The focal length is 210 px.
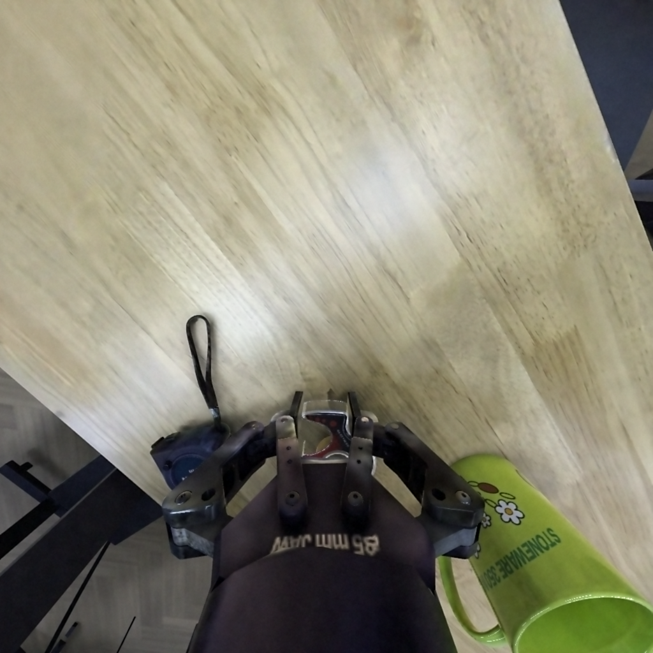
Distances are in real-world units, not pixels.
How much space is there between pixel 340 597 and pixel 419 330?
0.165 metres

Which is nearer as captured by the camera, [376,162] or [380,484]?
[380,484]

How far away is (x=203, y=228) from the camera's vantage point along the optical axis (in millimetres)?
163

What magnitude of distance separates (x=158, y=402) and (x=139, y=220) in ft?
0.533

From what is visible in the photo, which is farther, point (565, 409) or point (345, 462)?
point (565, 409)

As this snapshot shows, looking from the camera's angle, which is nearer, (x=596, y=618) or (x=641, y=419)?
(x=596, y=618)

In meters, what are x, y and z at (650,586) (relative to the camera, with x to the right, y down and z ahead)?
(0.386, 0.309, 0.246)

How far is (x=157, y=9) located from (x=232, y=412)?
0.972 feet

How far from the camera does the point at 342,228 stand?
16.1 centimetres

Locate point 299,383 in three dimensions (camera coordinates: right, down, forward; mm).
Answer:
(-25, 53, 192)

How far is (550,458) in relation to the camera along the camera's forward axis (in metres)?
0.207

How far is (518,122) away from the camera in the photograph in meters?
0.144

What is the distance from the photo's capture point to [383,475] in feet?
0.706

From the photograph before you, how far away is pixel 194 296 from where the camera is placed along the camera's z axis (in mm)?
175

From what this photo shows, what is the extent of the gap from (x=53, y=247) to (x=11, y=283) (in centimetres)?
5.4

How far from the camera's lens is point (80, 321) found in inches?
7.17

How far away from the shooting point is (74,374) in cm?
19.4

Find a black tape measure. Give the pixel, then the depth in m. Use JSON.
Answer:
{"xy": [194, 446], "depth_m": 0.172}
